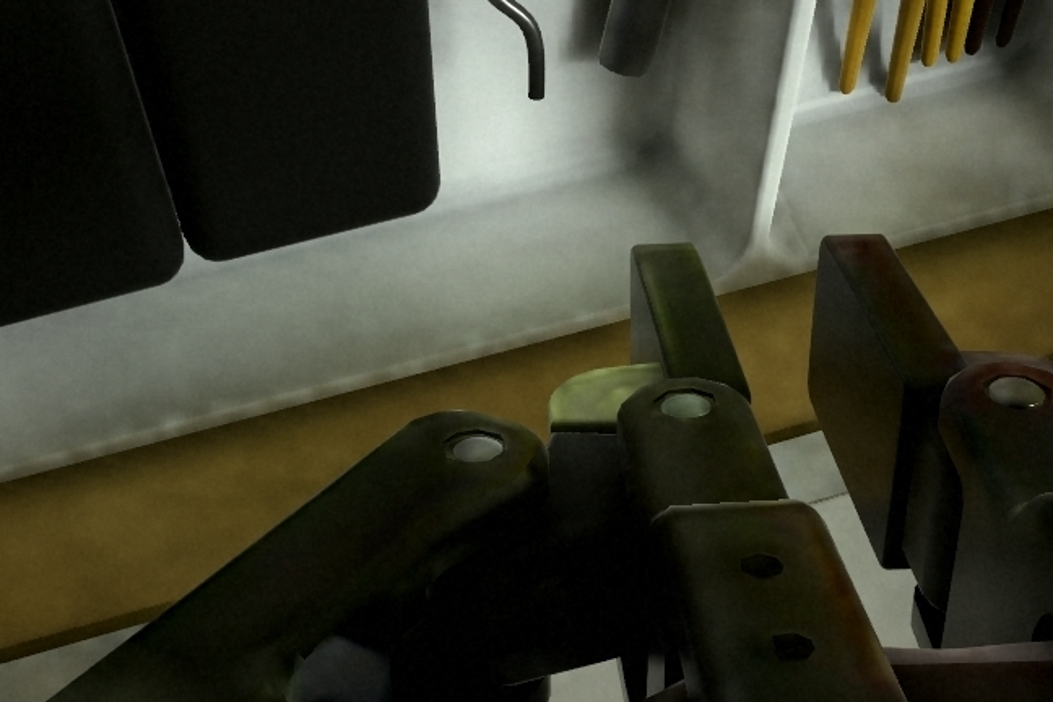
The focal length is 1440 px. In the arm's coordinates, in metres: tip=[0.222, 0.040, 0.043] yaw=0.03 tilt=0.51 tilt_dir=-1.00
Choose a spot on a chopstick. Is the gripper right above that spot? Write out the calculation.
Chopstick: at (896, 72)
Spot straight below the gripper: above the picture
Error right in the picture: about 0.100 m
Error up in the picture: about -0.089 m
Picture right, in the arm's axes = (cos(yaw), sin(yaw)) = (cos(0.03), sin(0.03)) = (1.000, 0.030)
Picture up, in the arm's axes = (-sin(yaw), cos(yaw)) = (-0.030, 1.000)
Move = error right * picture right + error up * picture up = 0.100 * (1.000, 0.030) + (-0.089) * (-0.030, 1.000) = (0.103, -0.086) m
Target = tip + move = (0.222, 0.040) + (0.103, -0.086) = (0.325, -0.046) m
Distance to move = sqrt(0.103^2 + (-0.086)^2) = 0.134 m
Lined up (within 0.02 m)? 0.134 >= 0.02, so no
